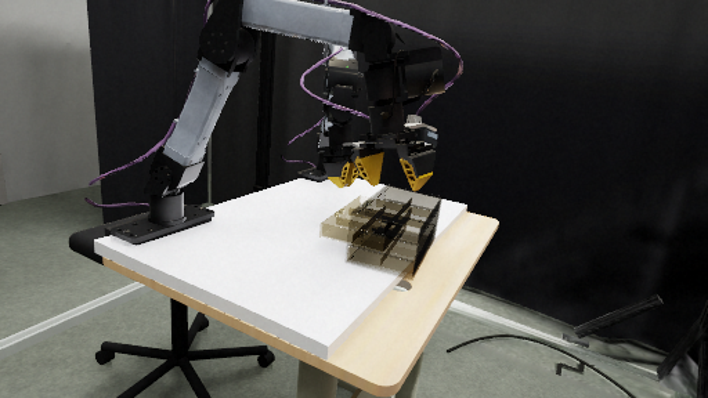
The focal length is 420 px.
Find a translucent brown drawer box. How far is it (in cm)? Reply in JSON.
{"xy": [393, 235], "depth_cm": 74.3}
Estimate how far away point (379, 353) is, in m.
0.58
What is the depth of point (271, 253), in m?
0.80
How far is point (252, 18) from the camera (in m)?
0.67
